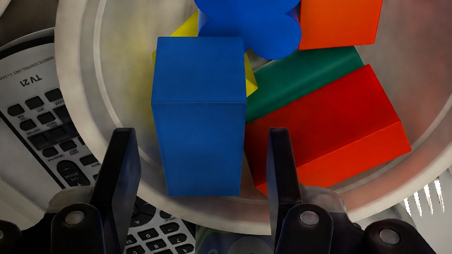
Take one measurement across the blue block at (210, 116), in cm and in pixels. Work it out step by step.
Actual span ≈ 2.9 cm
Endpoints: (153, 116), (245, 116)
Span in the image = 245 − 153 = 92 px
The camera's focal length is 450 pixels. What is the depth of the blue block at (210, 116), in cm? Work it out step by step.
Distance from the camera = focal length × actual span ÷ span in the image = 450 × 2.9 ÷ 92 = 14.2 cm
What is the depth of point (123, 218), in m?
0.14
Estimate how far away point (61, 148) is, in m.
0.22
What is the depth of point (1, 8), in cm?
18.7
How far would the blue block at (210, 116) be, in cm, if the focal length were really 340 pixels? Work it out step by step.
Distance from the camera = focal length × actual span ÷ span in the image = 340 × 2.9 ÷ 92 = 10.7 cm
